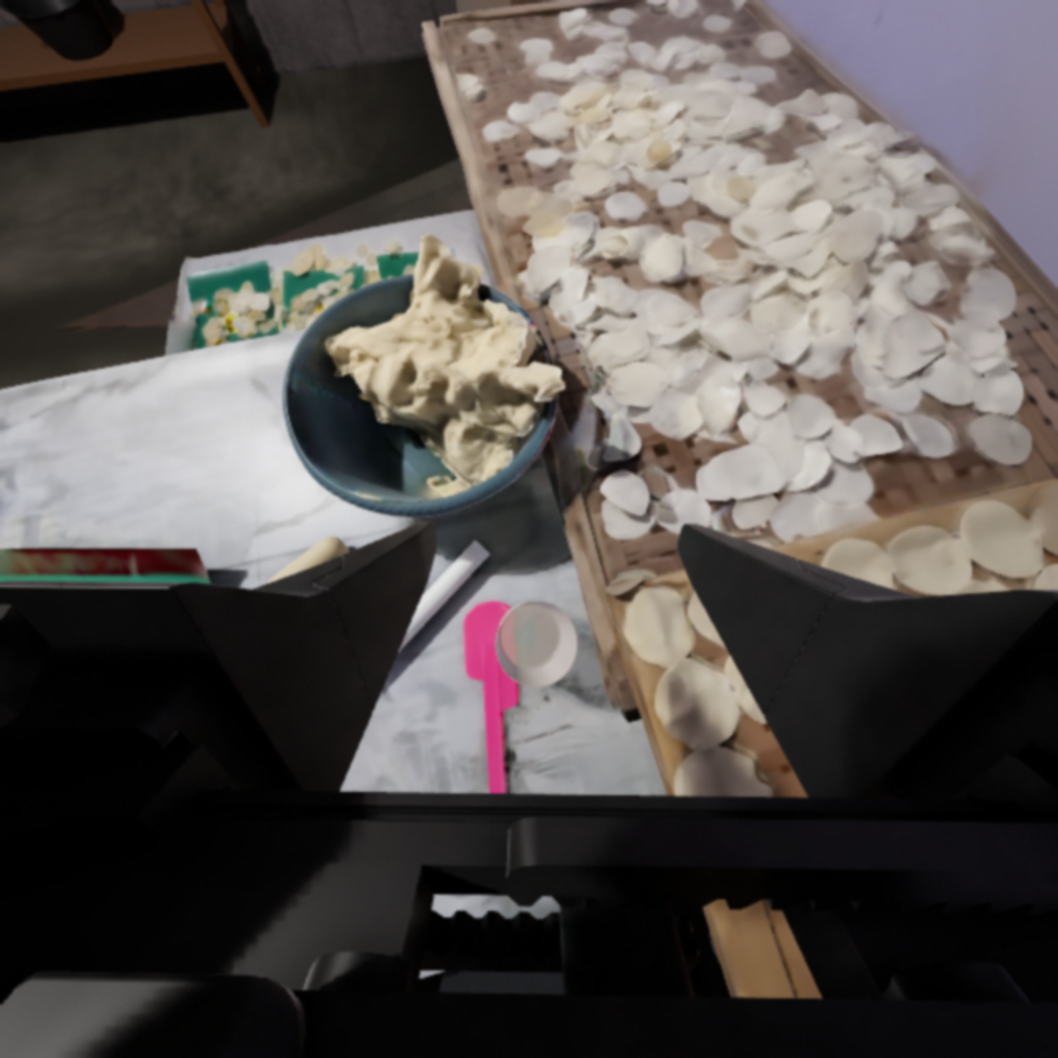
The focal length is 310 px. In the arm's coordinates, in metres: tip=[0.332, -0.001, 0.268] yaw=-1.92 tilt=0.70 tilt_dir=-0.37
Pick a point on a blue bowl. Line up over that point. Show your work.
Blue bowl: pixel (313, 394)
Where the gripper would land: (536, 576)
Gap right in the picture ~ -0.201 m
Gap up in the picture ~ 0.154 m
Picture right, in the arm's axes = (cos(yaw), sin(yaw)) = (cos(-1.92), sin(-1.92)) = (-0.342, -0.940)
Picture up, in the arm's axes = (-sin(yaw), cos(yaw)) = (0.940, -0.342)
Move = gap right * picture right + gap up * picture up = -0.201 * (-0.342, -0.940) + 0.154 * (0.940, -0.342) = (0.214, 0.136) m
Target = tip + move = (0.332, -0.001) + (0.214, 0.136) = (0.546, 0.135) m
Distance to move = sqrt(0.214**2 + 0.136**2) = 0.254 m
Already lined up (within 0.02 m)? 0.254 >= 0.02, so no
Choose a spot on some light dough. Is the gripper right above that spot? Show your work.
Light dough: pixel (478, 356)
Where the gripper would land: (536, 576)
Gap right in the picture ~ -0.050 m
Gap up in the picture ~ 0.168 m
Picture right, in the arm's axes = (cos(yaw), sin(yaw)) = (cos(-1.92), sin(-1.92)) = (-0.342, -0.940)
Picture up, in the arm's axes = (-sin(yaw), cos(yaw)) = (0.940, -0.342)
Move = gap right * picture right + gap up * picture up = -0.050 * (-0.342, -0.940) + 0.168 * (0.940, -0.342) = (0.175, -0.010) m
Target = tip + move = (0.332, -0.001) + (0.175, -0.010) = (0.507, -0.011) m
Distance to move = sqrt(0.175**2 + (-0.010)**2) = 0.175 m
Lined up (within 0.02 m)? 0.175 >= 0.02, so no
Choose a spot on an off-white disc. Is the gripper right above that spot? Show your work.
Off-white disc: pixel (738, 473)
Where the gripper would land: (536, 576)
Gap right in the picture ~ 0.183 m
Gap up in the picture ~ 0.091 m
Picture right, in the arm's axes = (cos(yaw), sin(yaw)) = (cos(-1.92), sin(-1.92)) = (-0.342, -0.940)
Picture up, in the arm's axes = (-sin(yaw), cos(yaw)) = (0.940, -0.342)
Move = gap right * picture right + gap up * picture up = 0.183 * (-0.342, -0.940) + 0.091 * (0.940, -0.342) = (0.023, -0.203) m
Target = tip + move = (0.332, -0.001) + (0.023, -0.203) = (0.355, -0.204) m
Distance to move = sqrt(0.023**2 + (-0.203)**2) = 0.204 m
Lined up (within 0.02 m)? 0.204 >= 0.02, so no
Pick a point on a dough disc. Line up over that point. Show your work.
Dough disc: pixel (989, 539)
Where the gripper would land: (536, 576)
Gap right in the picture ~ 0.359 m
Gap up in the picture ~ 0.026 m
Picture right, in the arm's axes = (cos(yaw), sin(yaw)) = (cos(-1.92), sin(-1.92)) = (-0.342, -0.940)
Picture up, in the arm's axes = (-sin(yaw), cos(yaw)) = (0.940, -0.342)
Move = gap right * picture right + gap up * picture up = 0.359 * (-0.342, -0.940) + 0.026 * (0.940, -0.342) = (-0.098, -0.346) m
Target = tip + move = (0.332, -0.001) + (-0.098, -0.346) = (0.234, -0.347) m
Distance to move = sqrt((-0.098)**2 + (-0.346)**2) = 0.360 m
Already lined up (within 0.02 m)? 0.360 >= 0.02, so no
